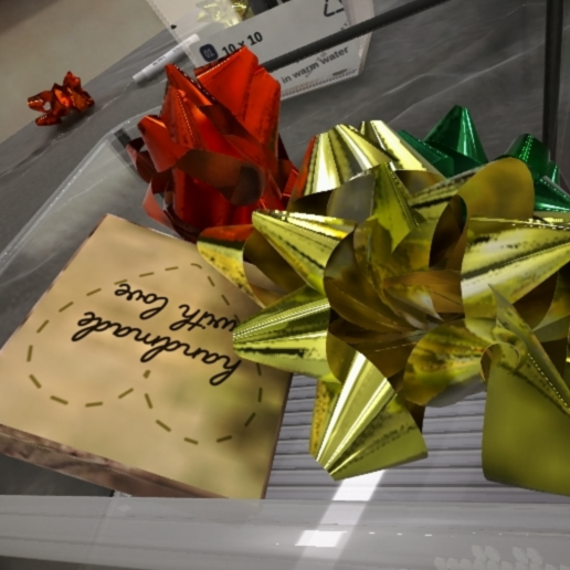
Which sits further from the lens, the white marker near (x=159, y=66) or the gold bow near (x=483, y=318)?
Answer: white marker
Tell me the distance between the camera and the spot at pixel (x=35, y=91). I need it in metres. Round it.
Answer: 1.56
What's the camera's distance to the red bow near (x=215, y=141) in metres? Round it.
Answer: 0.10
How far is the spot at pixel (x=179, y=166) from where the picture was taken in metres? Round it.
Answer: 0.11
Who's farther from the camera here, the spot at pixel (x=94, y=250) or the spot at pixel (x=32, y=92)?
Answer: spot at pixel (x=32, y=92)
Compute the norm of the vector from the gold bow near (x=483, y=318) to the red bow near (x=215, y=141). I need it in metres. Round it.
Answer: 0.07
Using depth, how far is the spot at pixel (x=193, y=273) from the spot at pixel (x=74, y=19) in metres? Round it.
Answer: 1.98
